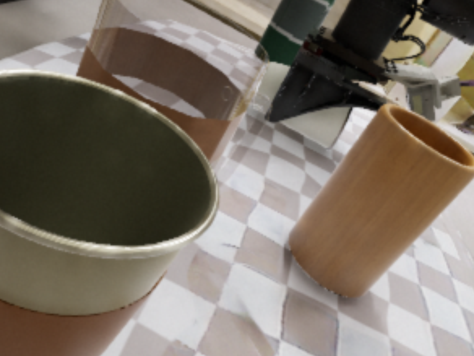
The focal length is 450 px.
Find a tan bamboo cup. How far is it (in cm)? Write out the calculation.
Pixel: (343, 220)
Opposite edges: (320, 286), (439, 127)
Apparent size = √((439 - 320)² + (286 - 127)²) = 199 px
Real size ≈ 13.7 cm
Distance from the camera = focal length × real size / apparent size = 450 × 13.7 / 199 = 31.0 cm
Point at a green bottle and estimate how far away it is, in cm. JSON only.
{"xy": [296, 15], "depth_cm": 66.0}
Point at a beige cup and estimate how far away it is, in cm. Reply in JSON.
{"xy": [104, 225], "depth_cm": 18.8}
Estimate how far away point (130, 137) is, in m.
0.172
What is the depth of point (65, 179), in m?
0.180
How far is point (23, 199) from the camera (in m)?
0.177
